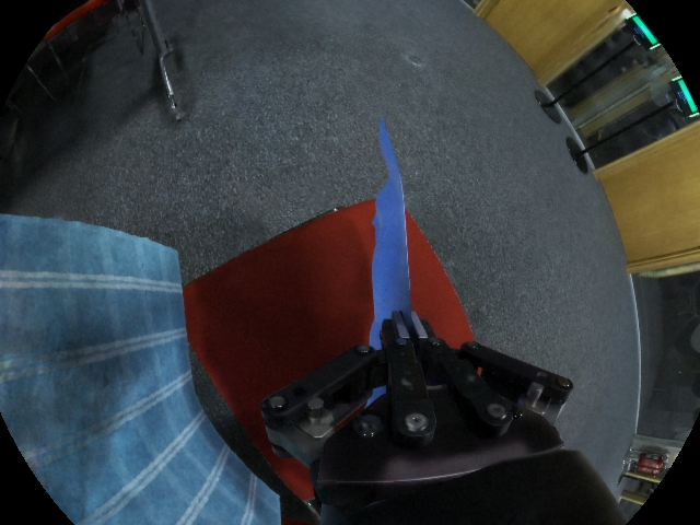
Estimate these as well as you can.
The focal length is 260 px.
Estimate the true distance between the blue cloth at (394, 253) and the point at (561, 413). [inches]
Answer: 69.1 in.
Which of the two, the point at (517, 426) or the blue cloth at (394, 253), is further from the camera?
Answer: The blue cloth at (394, 253).
Tell me whether the point at (255, 489) is closer to the camera than the point at (281, 58). Yes or no?
Answer: Yes.
Range to the point at (100, 261), in inches?
Answer: 6.0 in.
Is the point at (420, 418) less than 1 in from the camera? Yes or no?
Answer: No.
Find the distance between the point at (561, 413) and the camera. [inches]
Answer: 40.8 in.
Looking at this photo, what's the depth of the point at (335, 166), in inches?
Answer: 36.0 in.
